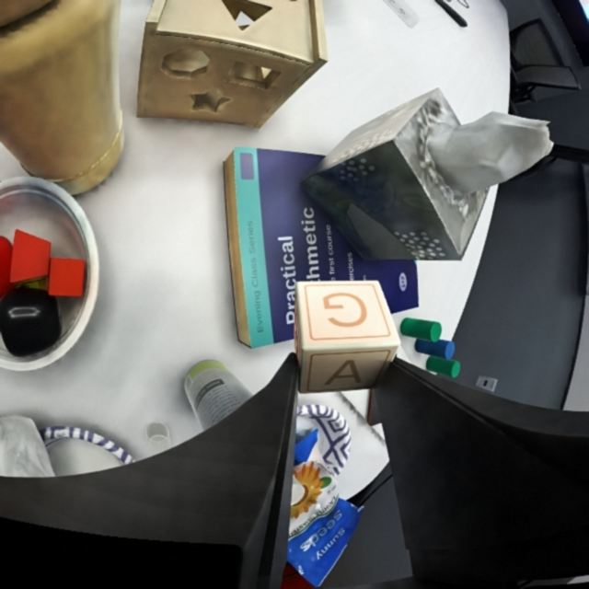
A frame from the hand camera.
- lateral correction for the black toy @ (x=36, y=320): left
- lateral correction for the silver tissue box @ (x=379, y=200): right
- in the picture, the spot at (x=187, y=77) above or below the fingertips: above
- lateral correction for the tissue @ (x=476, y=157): right
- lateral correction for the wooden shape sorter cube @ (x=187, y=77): left
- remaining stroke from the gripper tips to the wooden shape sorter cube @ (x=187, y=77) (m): 0.198
